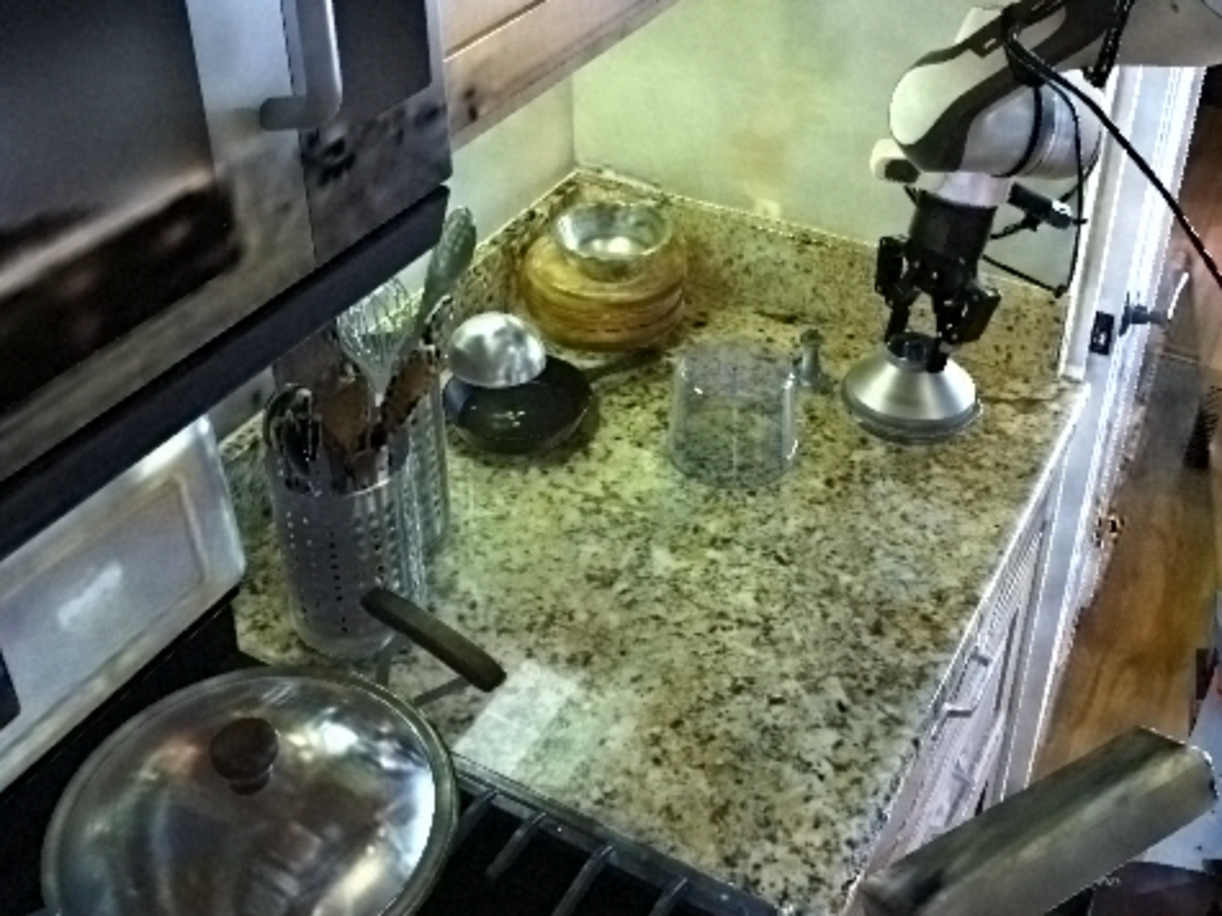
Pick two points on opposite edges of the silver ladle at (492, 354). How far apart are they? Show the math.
Real size ≈ 6.6 cm
Endpoints: (492, 313), (492, 388)
Apparent size = 388 - 313 = 75 px
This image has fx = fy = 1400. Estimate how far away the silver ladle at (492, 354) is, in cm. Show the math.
Distance = focal length * real size / apparent size = 1400 * 6.6 / 75 = 123.2 cm
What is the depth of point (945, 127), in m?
1.13
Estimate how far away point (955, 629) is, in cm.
123.2
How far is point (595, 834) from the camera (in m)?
1.03
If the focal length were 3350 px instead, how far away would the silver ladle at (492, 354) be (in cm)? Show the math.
Distance = focal length * real size / apparent size = 3350 * 6.6 / 75 = 294.8 cm
